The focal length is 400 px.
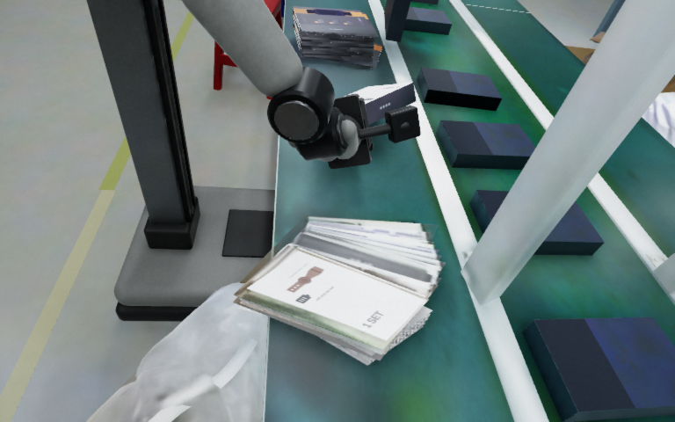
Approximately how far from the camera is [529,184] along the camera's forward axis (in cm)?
42.2

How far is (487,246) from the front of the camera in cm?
49.9

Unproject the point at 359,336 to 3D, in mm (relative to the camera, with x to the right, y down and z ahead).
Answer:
(23, 134, 427)

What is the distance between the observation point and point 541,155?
1.319ft

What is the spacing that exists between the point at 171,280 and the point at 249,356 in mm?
579

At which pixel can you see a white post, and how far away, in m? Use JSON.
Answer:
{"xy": [581, 131], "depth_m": 0.357}

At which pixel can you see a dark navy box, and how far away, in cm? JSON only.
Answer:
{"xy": [447, 82], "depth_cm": 91.3}

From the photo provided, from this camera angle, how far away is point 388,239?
57.9 cm

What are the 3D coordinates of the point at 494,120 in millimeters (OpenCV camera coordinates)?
(348, -202, 887)

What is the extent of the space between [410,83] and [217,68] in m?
1.741

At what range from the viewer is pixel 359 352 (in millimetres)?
437

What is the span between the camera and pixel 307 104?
39.8 centimetres

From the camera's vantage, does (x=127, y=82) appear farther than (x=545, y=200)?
Yes

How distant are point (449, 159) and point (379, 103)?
0.181 meters

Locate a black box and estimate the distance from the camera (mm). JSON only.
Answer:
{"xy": [397, 19], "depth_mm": 835}

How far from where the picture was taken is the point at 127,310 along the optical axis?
116.4 centimetres

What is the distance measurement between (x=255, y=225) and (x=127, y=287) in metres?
0.414

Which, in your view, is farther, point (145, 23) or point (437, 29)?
point (437, 29)

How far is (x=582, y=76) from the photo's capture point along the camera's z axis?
1.149ft

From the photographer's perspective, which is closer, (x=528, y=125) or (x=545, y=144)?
(x=545, y=144)
